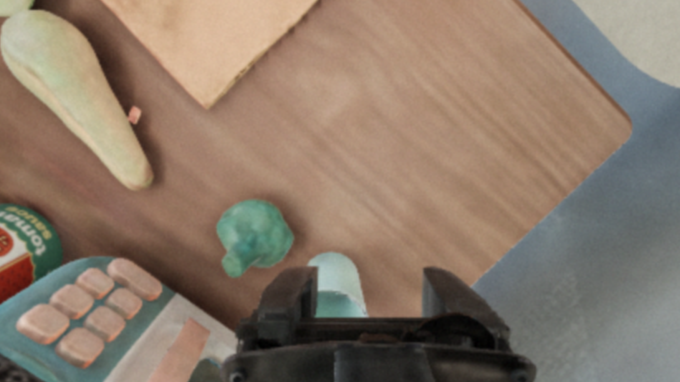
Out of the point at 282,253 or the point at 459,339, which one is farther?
the point at 282,253

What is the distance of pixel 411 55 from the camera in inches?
10.72

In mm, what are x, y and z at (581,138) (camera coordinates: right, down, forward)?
(162, -35, 283)

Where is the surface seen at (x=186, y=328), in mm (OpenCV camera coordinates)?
(-98, 88, 271)

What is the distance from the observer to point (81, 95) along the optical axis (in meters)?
0.252

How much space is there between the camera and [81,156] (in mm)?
293

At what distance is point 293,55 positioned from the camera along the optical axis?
27.4 centimetres

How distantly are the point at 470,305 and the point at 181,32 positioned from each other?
231 mm

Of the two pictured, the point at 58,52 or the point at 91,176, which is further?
the point at 91,176

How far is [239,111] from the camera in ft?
0.930

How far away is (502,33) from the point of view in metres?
0.268

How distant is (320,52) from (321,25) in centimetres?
1.6

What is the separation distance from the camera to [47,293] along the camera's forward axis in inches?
9.22

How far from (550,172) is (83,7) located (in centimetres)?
32.1

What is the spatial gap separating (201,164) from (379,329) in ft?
0.622

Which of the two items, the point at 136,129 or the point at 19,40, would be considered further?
the point at 136,129

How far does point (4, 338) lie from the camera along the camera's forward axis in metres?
0.200

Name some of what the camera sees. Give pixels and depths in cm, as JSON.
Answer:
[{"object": "green broccoli", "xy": [252, 237], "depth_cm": 26.7}, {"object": "toy vegetable", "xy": [53, 62], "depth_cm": 24.2}]
